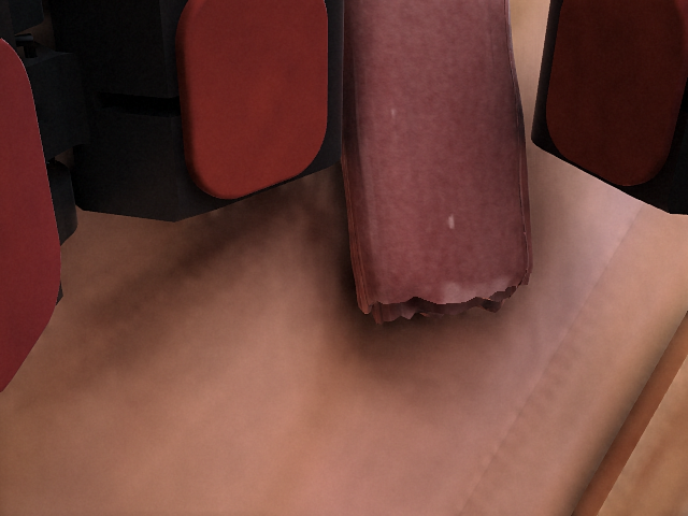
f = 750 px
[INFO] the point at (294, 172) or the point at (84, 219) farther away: the point at (84, 219)
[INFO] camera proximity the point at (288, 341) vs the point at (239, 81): the point at (239, 81)
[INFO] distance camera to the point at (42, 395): 15.4 cm
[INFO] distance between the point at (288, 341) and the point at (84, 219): 5.0 cm
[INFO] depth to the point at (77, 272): 15.7 cm
